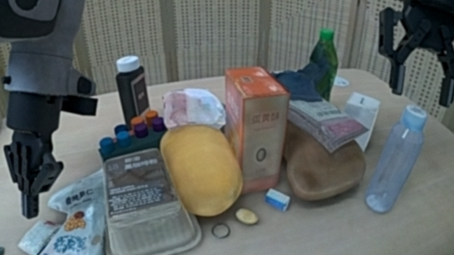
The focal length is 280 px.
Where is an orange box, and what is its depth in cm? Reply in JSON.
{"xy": [260, 97], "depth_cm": 33.0}
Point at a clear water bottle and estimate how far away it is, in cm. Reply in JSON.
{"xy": [399, 172], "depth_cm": 32.6}
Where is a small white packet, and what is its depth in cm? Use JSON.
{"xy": [29, 242], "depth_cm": 35.3}
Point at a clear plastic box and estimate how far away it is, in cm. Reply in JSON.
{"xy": [159, 227], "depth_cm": 33.5}
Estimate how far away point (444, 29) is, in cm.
22.6
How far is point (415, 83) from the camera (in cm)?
85.1
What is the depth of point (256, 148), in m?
0.379
